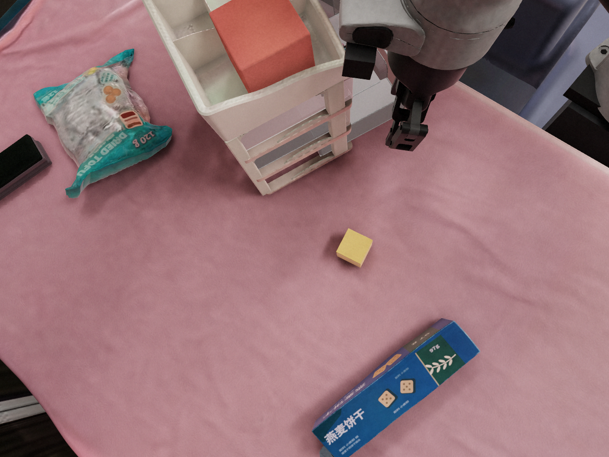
Q: Work out how far the blue long box seen at 371,413 is from the red cube seen at 264,39. [inches] No need to be exact.
A: 16 in
Q: Who is nearer to the camera, the yellow cube seen at 352,252 or point 504,3?
A: point 504,3
Q: In this image, which is closer: the red cube seen at 264,39 or the black rectangular block seen at 15,161?
A: the red cube
Q: In the actual world, the yellow cube seen at 352,252 is how far from the black rectangular block seen at 15,161? [inches] No need to be exact.
A: 21 in
Q: What is the direct line distance between point 592,135 and point 605,45? [inches] No need to be exact.
A: 5 in
Q: How far does the camera sit from the blue long box seen at 371,413? [inches] No need to be exact.
A: 20 in
Q: Checking: how far is point 455,7 from point 107,87? [inches] No need to be exact.
A: 21 in
Q: Is point 348,26 less than 9 in away from where the picture was taken? (yes/no)
A: no
